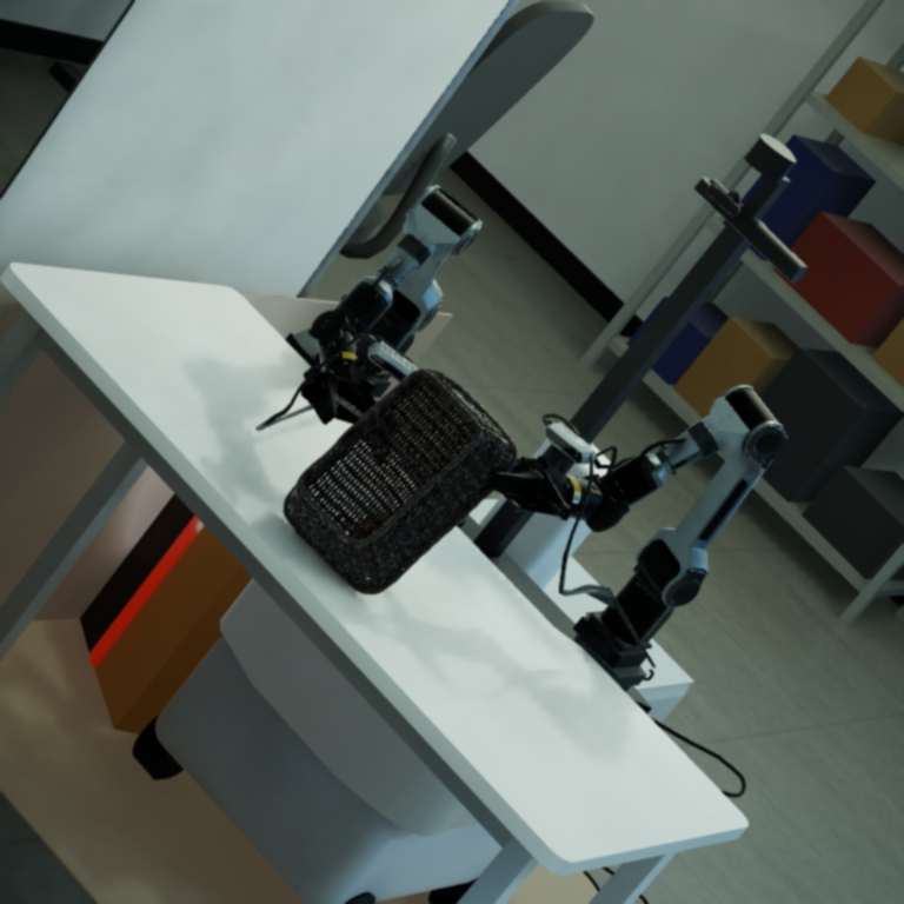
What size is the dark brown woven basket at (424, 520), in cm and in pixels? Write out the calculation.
Physical size ≈ 30.3 cm
Opposite edges: (319, 556), (479, 403)
Apparent size = sqrt((479 - 319)^2 + (556 - 403)^2) = 221 px
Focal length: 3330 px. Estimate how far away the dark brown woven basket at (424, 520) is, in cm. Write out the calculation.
Distance from the camera = focal length * physical size / apparent size = 3330 * 30.3 / 221 = 456.6 cm
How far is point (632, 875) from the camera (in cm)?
477.8
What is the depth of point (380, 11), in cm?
505.7
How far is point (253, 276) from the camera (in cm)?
535.0
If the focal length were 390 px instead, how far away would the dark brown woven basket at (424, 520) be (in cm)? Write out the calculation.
Distance from the camera = focal length * physical size / apparent size = 390 * 30.3 / 221 = 53.5 cm
